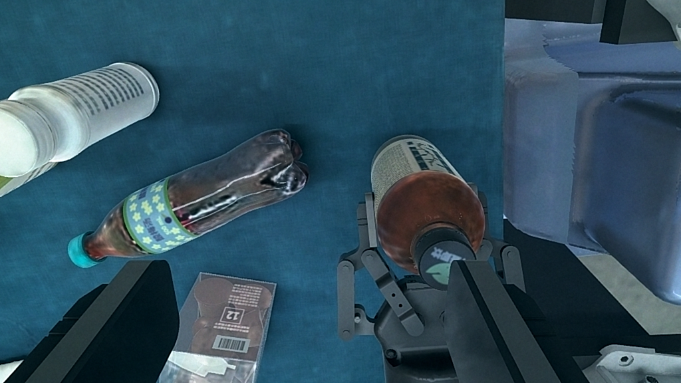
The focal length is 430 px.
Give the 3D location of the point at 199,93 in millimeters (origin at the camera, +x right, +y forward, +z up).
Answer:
(-127, 385, 88)

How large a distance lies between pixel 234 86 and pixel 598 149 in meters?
0.446

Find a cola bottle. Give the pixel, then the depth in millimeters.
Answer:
(232, 173), 355 millimeters

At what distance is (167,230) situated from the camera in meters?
0.370

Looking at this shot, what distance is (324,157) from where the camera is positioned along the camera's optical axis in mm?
409

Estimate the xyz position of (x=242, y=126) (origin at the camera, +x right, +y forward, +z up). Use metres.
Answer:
(-0.091, 0.397, 0.060)

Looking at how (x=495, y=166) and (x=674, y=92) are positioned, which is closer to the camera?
(x=495, y=166)

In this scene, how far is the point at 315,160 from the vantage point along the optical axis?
41.0cm

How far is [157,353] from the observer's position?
0.289ft

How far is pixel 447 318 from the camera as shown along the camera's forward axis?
96 mm

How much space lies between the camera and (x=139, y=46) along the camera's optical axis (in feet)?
1.211

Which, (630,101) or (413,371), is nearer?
(413,371)

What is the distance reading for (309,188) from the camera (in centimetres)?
42.2

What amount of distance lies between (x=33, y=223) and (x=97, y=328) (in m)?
0.459

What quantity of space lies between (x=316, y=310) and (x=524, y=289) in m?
0.248

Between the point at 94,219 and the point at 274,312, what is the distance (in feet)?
0.696

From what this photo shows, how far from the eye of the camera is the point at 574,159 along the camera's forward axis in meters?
0.574

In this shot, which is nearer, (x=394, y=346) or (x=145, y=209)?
(x=394, y=346)
